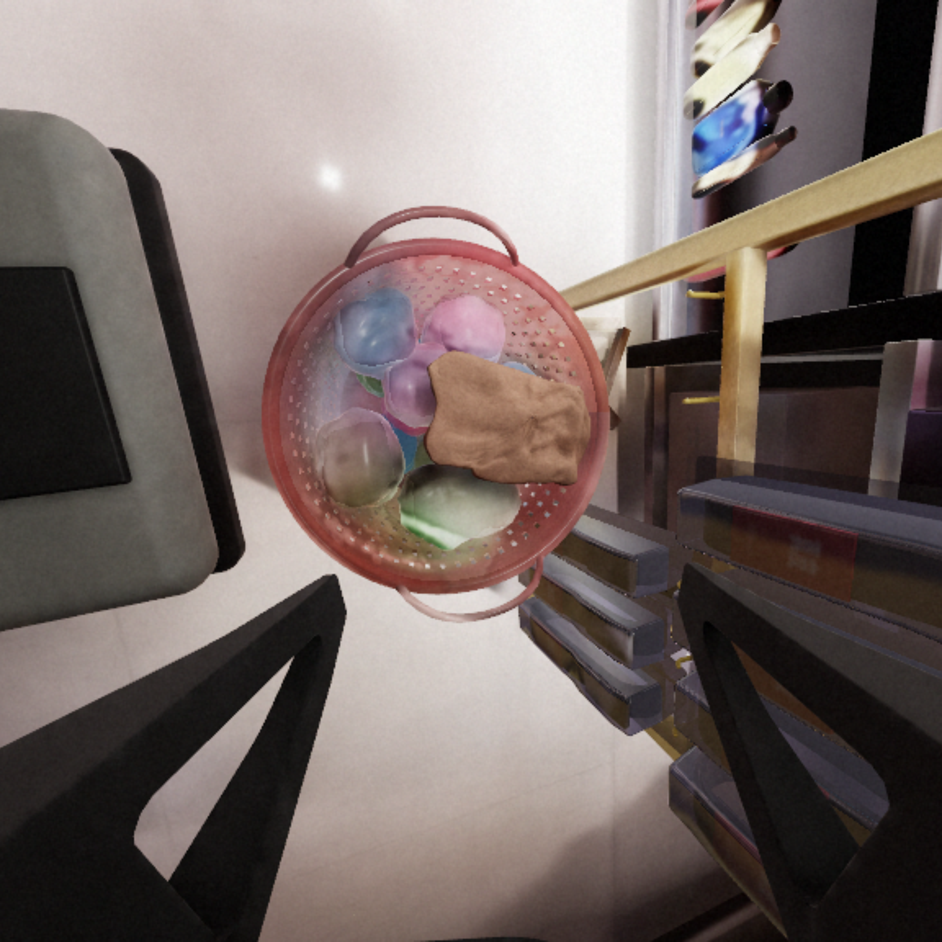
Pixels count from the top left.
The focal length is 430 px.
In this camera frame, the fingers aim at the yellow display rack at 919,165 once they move up.
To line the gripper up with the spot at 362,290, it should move 5.4 inches to the left and 1.5 inches up.
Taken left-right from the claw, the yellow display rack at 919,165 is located 8.6 inches to the right.
